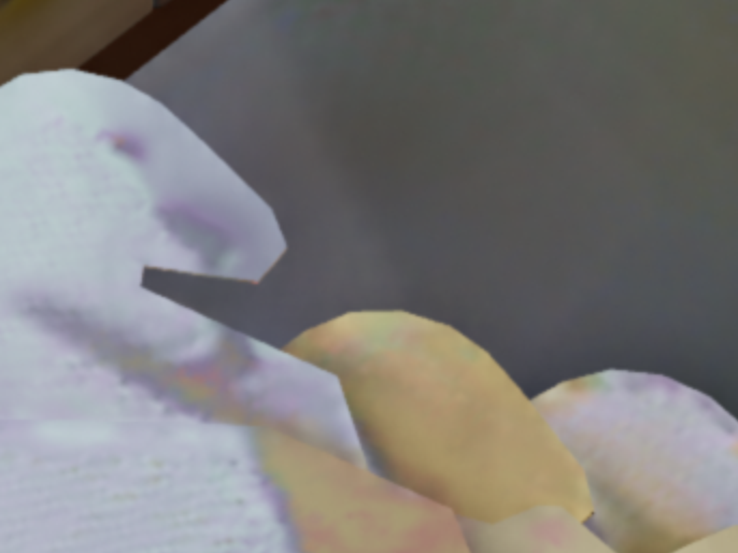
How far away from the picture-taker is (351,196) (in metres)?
0.389

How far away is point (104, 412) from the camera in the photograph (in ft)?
1.086

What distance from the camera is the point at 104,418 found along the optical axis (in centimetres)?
33.1

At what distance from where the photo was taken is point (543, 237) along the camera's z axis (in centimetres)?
38.4

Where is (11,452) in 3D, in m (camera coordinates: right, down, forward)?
(-0.037, 0.018, 0.328)

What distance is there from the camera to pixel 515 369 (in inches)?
14.55

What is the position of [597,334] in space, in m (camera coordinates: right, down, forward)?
(0.027, 0.007, 0.373)

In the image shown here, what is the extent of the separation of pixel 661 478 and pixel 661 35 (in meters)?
0.088

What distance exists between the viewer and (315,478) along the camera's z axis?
32.5 centimetres

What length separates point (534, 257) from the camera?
15.04 inches

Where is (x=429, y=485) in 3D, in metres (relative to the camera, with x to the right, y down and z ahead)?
(0.006, 0.022, 0.335)

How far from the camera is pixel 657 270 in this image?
0.380 m

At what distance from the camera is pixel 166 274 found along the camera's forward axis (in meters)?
0.380

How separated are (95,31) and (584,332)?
23.8cm

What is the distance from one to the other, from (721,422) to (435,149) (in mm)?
67
